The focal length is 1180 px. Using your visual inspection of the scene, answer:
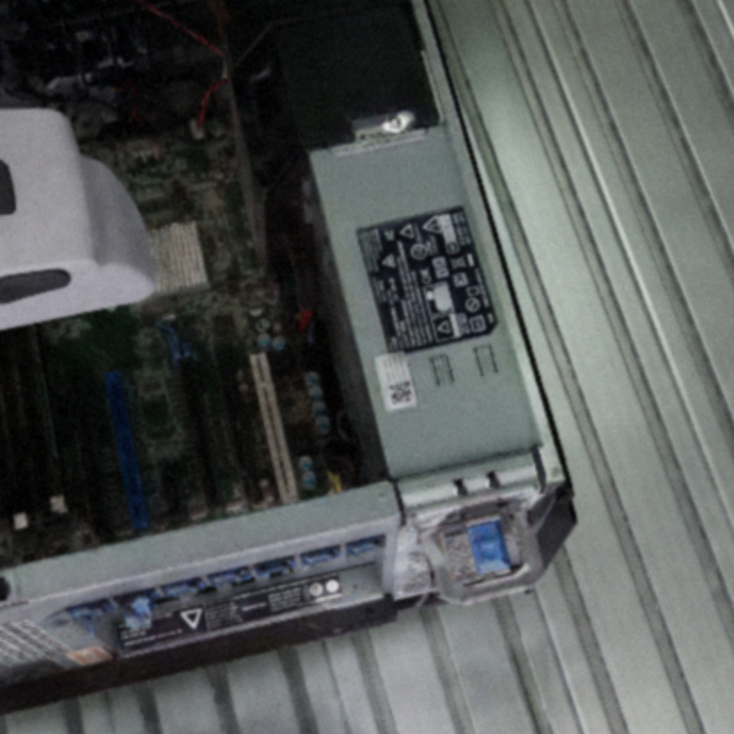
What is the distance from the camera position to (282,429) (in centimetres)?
64.4

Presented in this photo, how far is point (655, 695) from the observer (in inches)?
24.51

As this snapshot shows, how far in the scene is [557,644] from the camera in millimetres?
634

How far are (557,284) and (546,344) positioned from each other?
4.0 centimetres

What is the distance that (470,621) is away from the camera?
63.9 centimetres

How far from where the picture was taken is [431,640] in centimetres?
64.7

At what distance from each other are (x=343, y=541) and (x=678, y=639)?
0.784ft

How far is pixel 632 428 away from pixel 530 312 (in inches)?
3.63

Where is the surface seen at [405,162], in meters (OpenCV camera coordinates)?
(0.018, -0.093, 0.552)

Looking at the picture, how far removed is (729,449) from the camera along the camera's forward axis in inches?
26.66

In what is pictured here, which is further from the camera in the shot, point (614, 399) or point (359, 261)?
point (614, 399)

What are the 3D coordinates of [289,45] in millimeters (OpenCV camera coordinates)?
(-36, -151, 575)

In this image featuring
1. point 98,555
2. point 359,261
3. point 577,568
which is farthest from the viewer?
point 577,568

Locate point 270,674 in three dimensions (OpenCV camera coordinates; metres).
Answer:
(-0.053, 0.167, 0.628)

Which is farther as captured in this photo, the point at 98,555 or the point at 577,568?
the point at 577,568

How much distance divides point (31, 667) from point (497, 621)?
0.812 ft

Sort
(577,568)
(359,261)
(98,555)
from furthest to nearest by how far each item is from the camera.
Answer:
(577,568), (359,261), (98,555)

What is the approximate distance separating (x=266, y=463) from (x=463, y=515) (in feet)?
0.612

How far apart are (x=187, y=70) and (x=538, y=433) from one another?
37.1 cm

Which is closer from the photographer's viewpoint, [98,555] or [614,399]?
[98,555]

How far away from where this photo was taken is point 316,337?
0.677 metres

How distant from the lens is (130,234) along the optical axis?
494 mm

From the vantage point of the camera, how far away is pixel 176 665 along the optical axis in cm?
61.0
